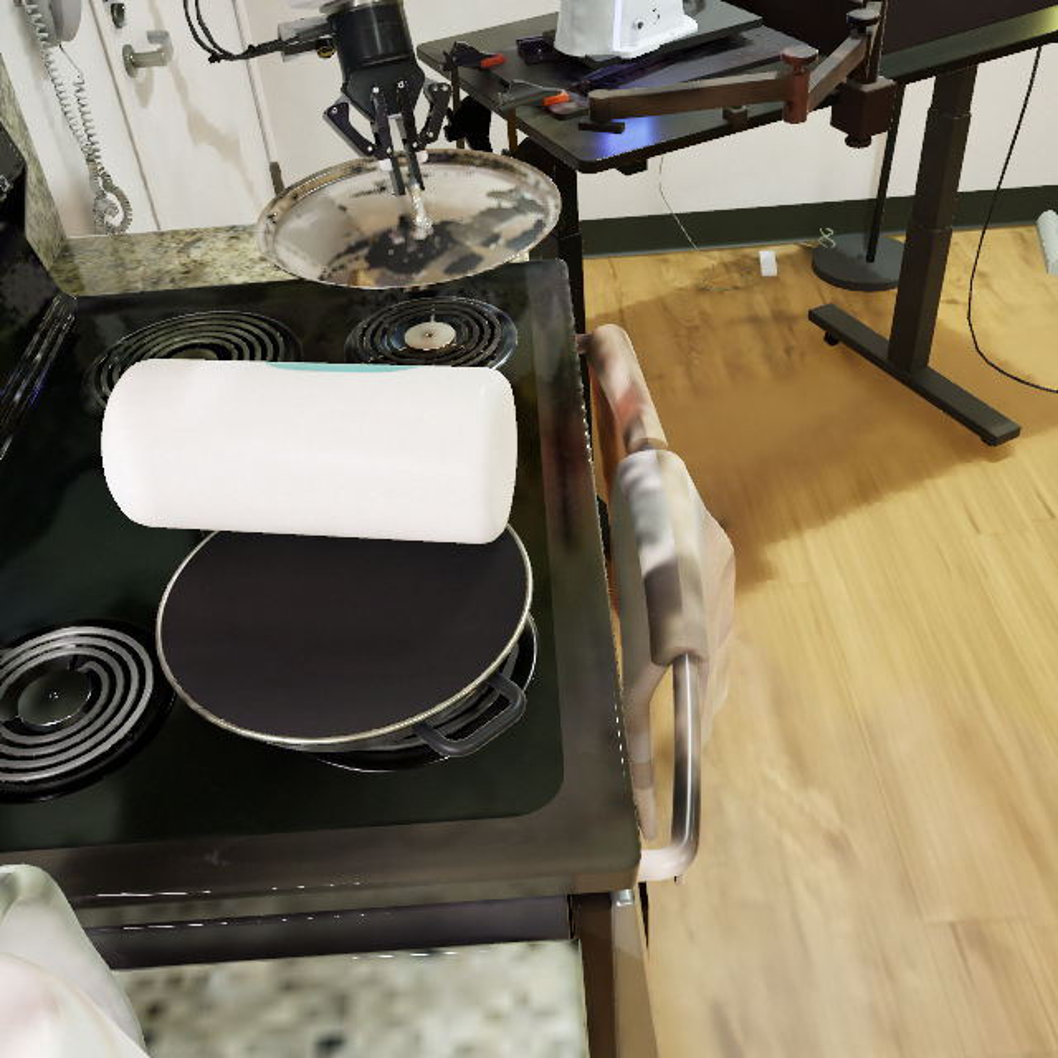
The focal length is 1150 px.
wondering how long the wipes canister at <452, 460> is
I need it in mm.
It comes to about 285 millimetres.

How broad is the wipes canister at <452, 460>? I need it in mm.
Around 119 millimetres, I'd say.

What's the depth of the black pot at <430, 738> in this frame? I need it in mm.
Close to 716 millimetres.

distance from camera to the wipes canister at <452, 460>? I need it in mm.
About 755 millimetres.

